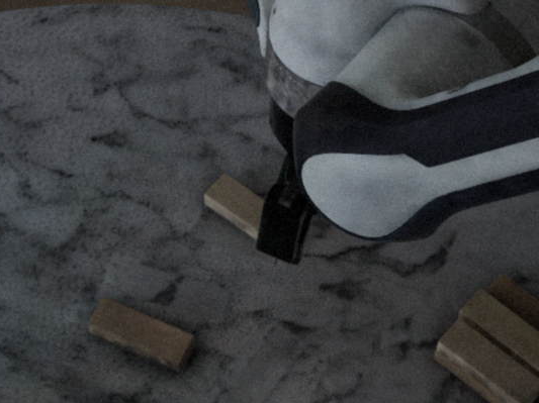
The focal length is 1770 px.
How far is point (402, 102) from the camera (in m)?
0.93
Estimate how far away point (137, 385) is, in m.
1.28
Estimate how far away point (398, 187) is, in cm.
93.0
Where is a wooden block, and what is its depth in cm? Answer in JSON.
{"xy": [236, 201], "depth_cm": 133.5}
